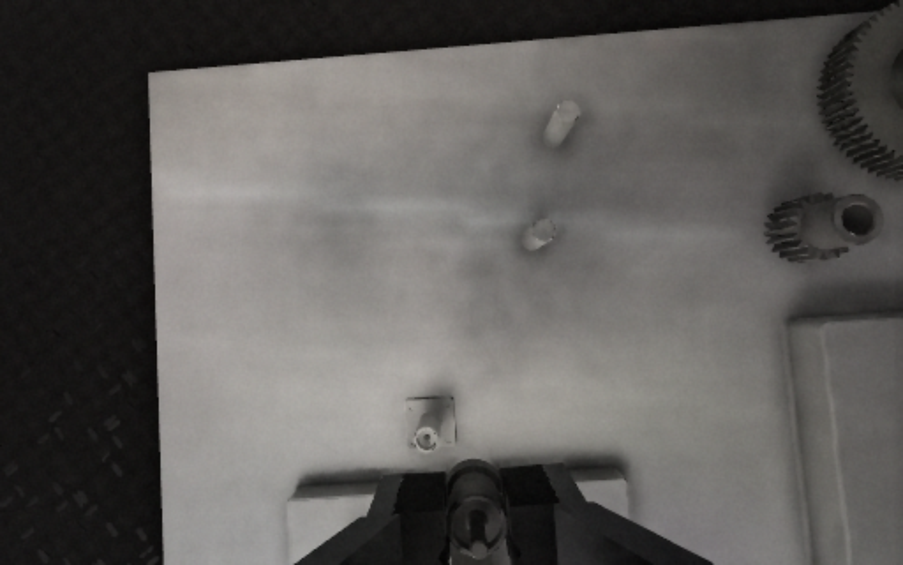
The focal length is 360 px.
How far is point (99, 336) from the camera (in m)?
0.140
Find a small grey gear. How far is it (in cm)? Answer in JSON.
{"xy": [828, 225], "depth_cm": 11.1}
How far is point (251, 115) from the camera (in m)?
0.136
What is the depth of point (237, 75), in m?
0.137
